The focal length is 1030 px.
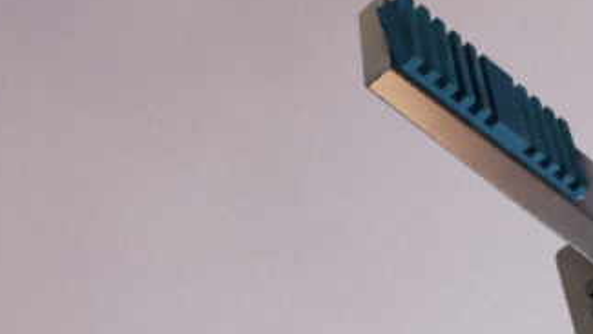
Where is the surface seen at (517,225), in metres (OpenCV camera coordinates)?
(0.182, 0.048, 0.843)

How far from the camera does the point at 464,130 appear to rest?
0.560 ft

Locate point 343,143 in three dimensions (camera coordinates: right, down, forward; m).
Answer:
(0.039, -0.020, 0.849)

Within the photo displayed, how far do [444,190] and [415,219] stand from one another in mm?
34

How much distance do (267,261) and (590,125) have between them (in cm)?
28.9

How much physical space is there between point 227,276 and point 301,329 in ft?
0.251

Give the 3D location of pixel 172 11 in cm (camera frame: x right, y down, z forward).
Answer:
(-10.1, -12.7, 85.2)

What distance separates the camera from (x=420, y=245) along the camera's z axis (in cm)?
85.0

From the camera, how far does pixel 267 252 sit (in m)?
0.859

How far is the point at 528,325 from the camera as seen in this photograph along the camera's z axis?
0.847m

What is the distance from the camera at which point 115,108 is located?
860mm

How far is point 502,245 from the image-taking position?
845mm

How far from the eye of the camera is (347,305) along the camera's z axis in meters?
0.857

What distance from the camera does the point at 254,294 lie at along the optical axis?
862 millimetres

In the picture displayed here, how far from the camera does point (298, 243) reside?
2.811 ft
